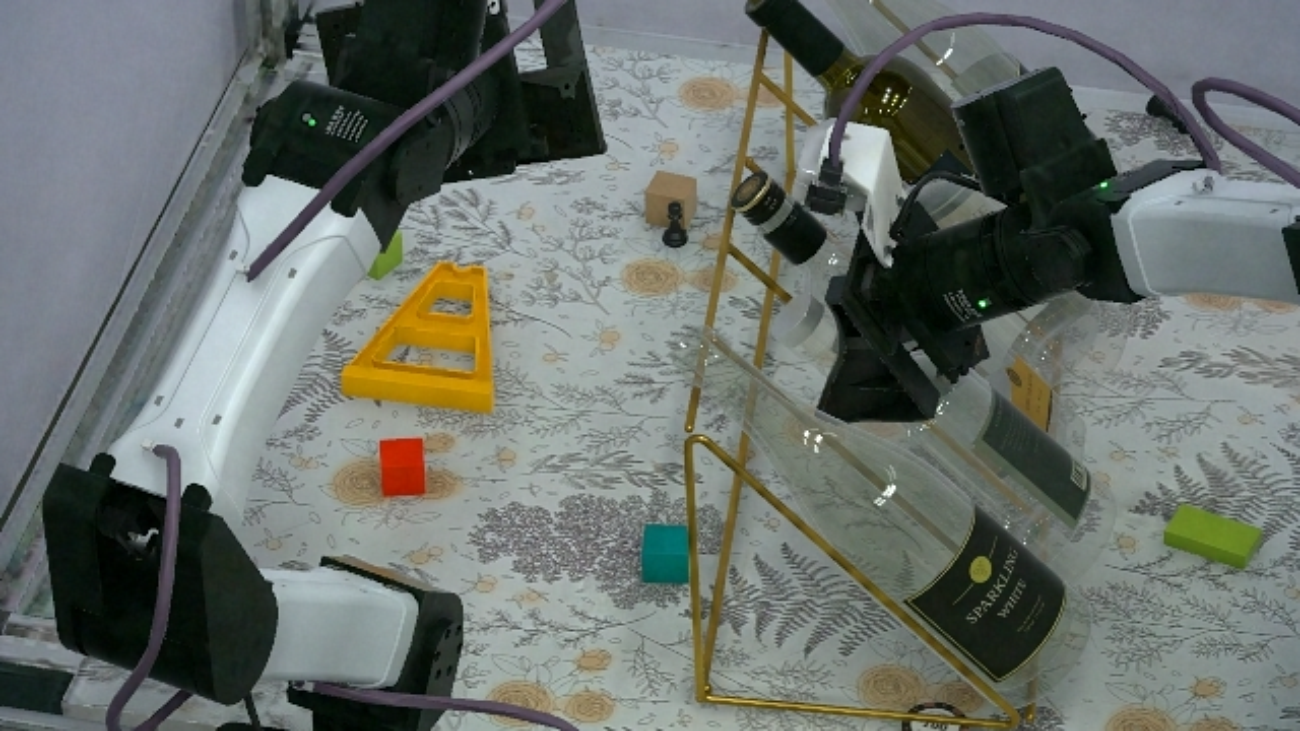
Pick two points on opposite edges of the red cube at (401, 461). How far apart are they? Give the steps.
True size: about 3.5 cm
Endpoints: (400, 438), (404, 495)
Size in pixels = sqrt((404 - 400)^2 + (495 - 438)^2) = 57 px
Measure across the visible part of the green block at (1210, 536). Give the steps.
True size: about 5.5 cm
Endpoints: (1170, 523), (1257, 551)
Size in pixels = sqrt((1257 - 1170)^2 + (551 - 523)^2) = 91 px
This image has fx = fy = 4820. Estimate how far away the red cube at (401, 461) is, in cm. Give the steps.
Depth = focal length * true size / size in pixels = 4820 * 3.5 / 57 = 296.0 cm
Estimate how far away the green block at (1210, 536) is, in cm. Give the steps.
Depth = focal length * true size / size in pixels = 4820 * 5.5 / 91 = 291.3 cm
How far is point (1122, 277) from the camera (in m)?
2.574
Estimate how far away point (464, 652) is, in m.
2.838
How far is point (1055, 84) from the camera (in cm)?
263.8
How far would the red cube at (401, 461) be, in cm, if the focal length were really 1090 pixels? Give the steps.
Depth = focal length * true size / size in pixels = 1090 * 3.5 / 57 = 66.9 cm
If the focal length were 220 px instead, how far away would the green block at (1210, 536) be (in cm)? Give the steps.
Depth = focal length * true size / size in pixels = 220 * 5.5 / 91 = 13.3 cm
